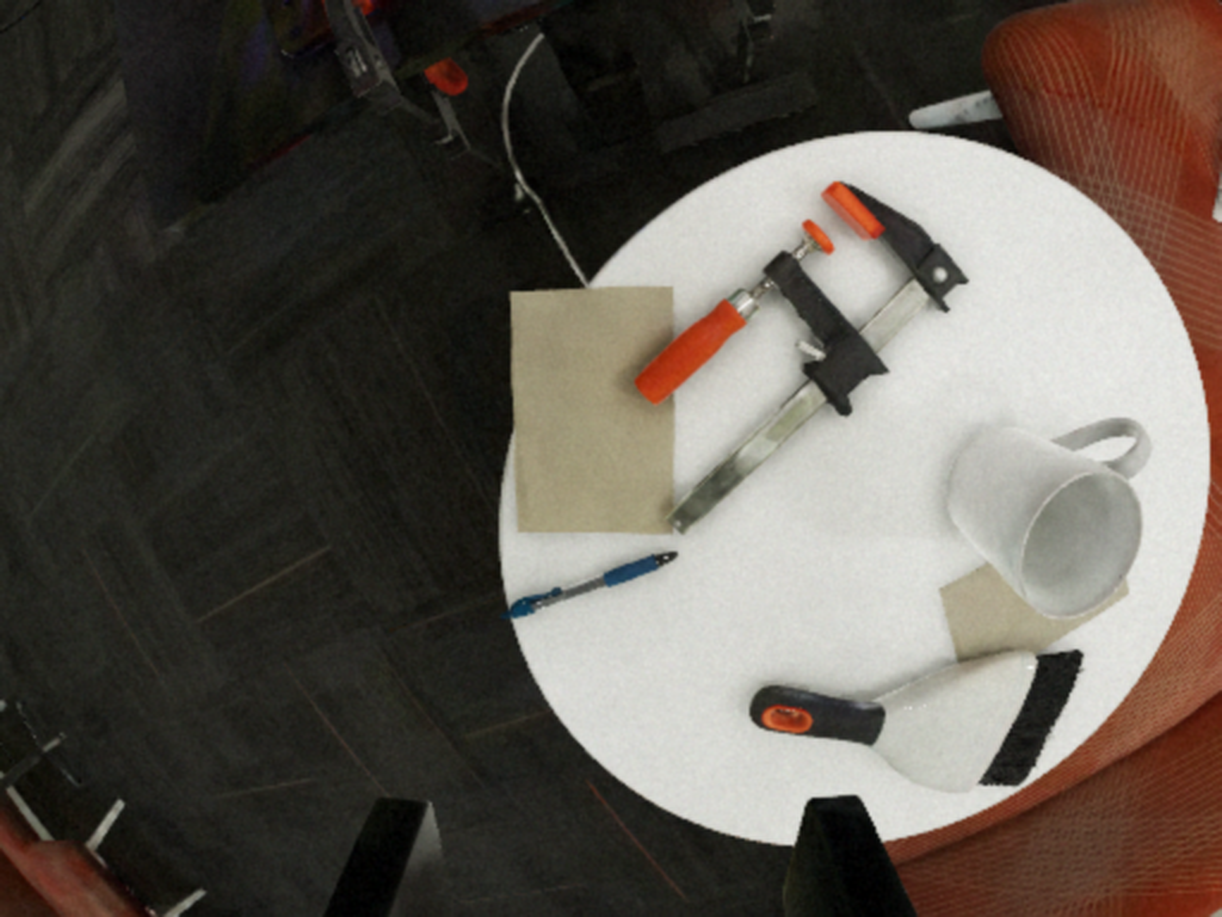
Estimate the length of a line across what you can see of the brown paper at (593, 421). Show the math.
Actual size ≈ 16.6 cm
Edge pixels: (593, 286), (593, 532)
Size in the image = 532 − 286 = 246 px
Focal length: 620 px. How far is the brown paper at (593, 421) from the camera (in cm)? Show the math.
Depth = focal length × actual size ÷ size in the image = 620 × 16.6 ÷ 246 = 41.8 cm
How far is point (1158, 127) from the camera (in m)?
0.489
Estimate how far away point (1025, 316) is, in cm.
35.0
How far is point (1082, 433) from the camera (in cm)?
31.6
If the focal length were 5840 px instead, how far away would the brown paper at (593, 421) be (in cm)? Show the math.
Depth = focal length × actual size ÷ size in the image = 5840 × 16.6 ÷ 246 = 394.1 cm
